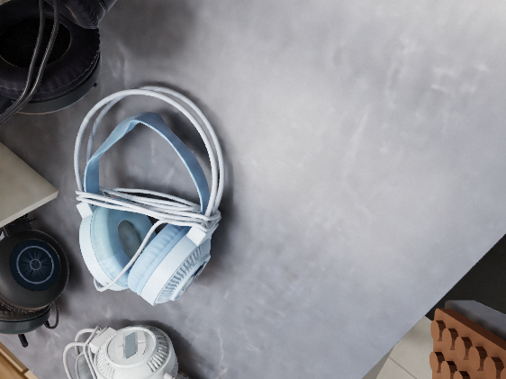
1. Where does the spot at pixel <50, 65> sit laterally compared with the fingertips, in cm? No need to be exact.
Roughly 9 cm left for the spot at pixel <50, 65>.
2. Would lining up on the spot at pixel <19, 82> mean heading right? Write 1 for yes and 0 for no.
0
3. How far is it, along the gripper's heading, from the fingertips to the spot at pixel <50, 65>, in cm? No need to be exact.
Still 40 cm.
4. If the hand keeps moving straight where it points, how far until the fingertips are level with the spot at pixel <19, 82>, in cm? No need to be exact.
39 cm along the approach axis.
